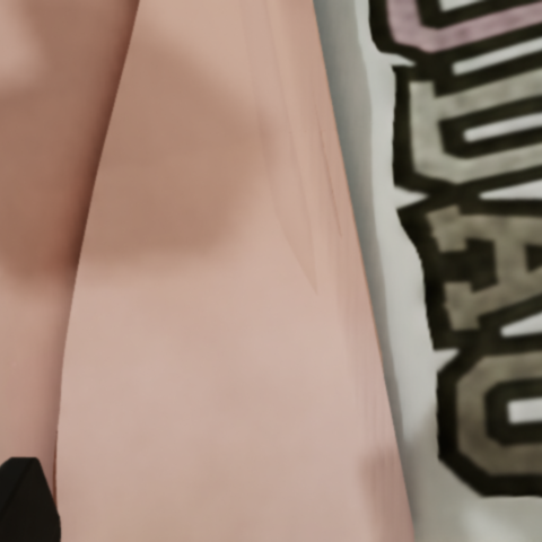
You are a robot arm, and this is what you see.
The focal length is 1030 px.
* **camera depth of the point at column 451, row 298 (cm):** 16
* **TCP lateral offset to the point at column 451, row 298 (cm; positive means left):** -2
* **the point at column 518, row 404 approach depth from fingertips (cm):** 3
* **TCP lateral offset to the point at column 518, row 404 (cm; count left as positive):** -3
